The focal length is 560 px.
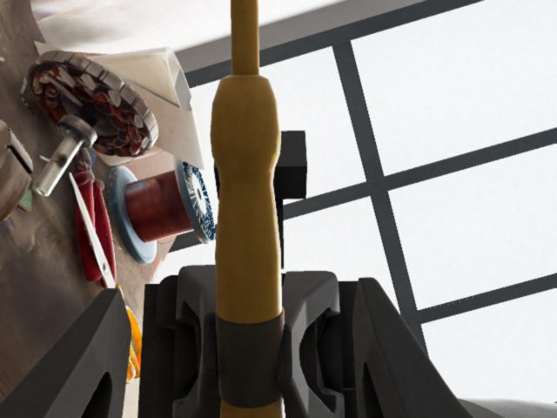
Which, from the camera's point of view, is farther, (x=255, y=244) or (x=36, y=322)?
(x=36, y=322)

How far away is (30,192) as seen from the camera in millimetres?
459

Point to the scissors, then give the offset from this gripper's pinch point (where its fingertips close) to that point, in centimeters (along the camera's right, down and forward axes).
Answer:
[105, 273], offset (-15.6, 4.3, 41.9)

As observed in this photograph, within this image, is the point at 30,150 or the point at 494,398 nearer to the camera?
the point at 30,150

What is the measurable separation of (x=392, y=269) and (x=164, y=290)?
175.9cm

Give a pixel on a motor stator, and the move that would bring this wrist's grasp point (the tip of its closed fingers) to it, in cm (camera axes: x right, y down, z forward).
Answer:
(74, 87), offset (-16.6, -12.1, 36.4)

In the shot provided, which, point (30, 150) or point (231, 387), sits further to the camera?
point (30, 150)

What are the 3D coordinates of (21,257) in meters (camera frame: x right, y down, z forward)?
(-0.197, 0.037, 0.427)

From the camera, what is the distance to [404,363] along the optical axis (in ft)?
0.259

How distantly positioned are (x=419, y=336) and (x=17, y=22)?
174.1 centimetres

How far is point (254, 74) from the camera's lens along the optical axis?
0.428 ft

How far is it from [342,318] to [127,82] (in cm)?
44.6

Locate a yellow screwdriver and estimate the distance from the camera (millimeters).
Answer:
[255,307], 137 millimeters

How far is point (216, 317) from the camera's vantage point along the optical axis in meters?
0.144

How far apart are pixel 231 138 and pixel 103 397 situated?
61 millimetres

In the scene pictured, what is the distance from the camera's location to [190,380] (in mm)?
209

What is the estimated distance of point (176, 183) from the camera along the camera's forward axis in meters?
0.668

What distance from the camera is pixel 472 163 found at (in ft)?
6.007

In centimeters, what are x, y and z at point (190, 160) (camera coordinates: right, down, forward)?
(-9.8, -5.3, 61.4)

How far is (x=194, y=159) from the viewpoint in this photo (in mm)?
618
